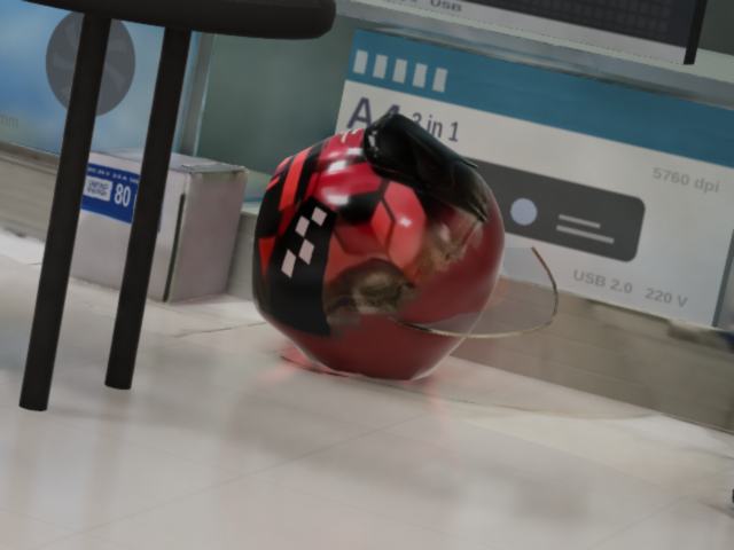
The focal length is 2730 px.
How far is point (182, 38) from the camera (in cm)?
254.0
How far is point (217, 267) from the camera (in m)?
3.139
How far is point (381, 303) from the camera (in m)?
2.800
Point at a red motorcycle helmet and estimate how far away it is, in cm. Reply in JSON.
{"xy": [328, 273], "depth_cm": 281.0}
